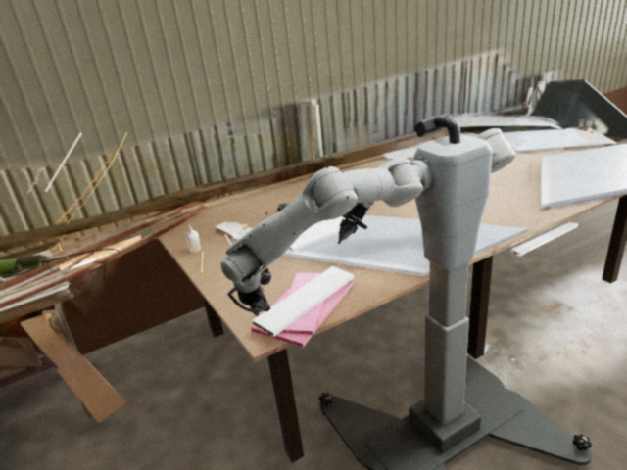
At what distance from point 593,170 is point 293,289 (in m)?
1.695

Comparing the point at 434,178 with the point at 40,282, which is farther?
the point at 40,282

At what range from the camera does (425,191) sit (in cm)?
150.1

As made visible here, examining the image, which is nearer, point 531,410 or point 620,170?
point 531,410

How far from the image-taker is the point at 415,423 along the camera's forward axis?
80.29 inches

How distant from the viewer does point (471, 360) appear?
7.775 ft

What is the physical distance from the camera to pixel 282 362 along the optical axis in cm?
177.6

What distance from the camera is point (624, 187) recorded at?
2.221 m

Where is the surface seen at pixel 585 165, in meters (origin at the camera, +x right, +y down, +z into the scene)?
(1.398, -0.355, 2.481)

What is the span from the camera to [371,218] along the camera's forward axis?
2232mm

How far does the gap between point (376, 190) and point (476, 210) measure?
41.0cm

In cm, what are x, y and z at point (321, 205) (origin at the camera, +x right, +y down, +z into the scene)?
(2.1, -7.6, 123.0)

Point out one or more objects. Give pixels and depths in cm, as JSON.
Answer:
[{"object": "long red brown stick", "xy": [200, 211], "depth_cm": 251.2}, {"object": "white panel", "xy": [561, 172], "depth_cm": 243.5}, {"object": "long white slab", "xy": [323, 281], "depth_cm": 176.0}, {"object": "pink panel", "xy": [332, 299], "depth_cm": 171.5}]

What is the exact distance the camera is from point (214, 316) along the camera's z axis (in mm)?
2735

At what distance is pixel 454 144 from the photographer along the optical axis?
145.6 cm

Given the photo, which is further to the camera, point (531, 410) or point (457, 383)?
point (531, 410)

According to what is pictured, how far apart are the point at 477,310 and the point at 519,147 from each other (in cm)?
112.8

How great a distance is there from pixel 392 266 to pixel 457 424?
709 mm
